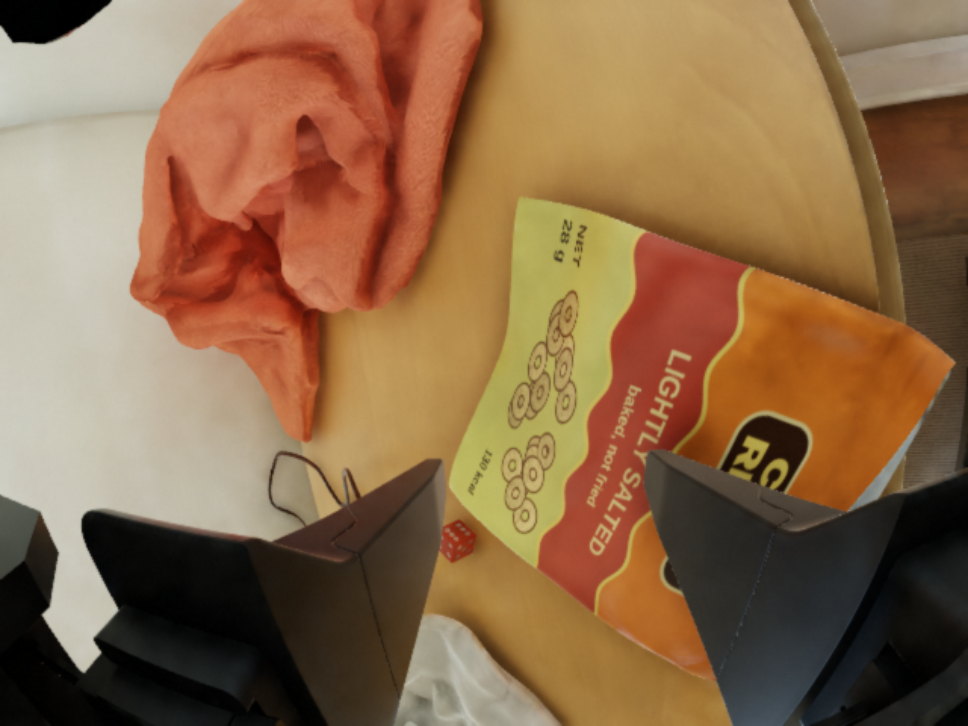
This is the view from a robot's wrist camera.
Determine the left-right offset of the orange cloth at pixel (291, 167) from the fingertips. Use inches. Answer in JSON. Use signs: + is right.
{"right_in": -4.3}
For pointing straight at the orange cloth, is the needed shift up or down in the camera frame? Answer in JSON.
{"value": "up"}
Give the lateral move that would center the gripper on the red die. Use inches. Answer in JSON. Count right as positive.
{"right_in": -1.1}
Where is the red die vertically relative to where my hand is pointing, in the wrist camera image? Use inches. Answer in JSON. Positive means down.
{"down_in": 3.2}
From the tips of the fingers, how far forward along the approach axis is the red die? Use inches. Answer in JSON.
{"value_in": 3.3}
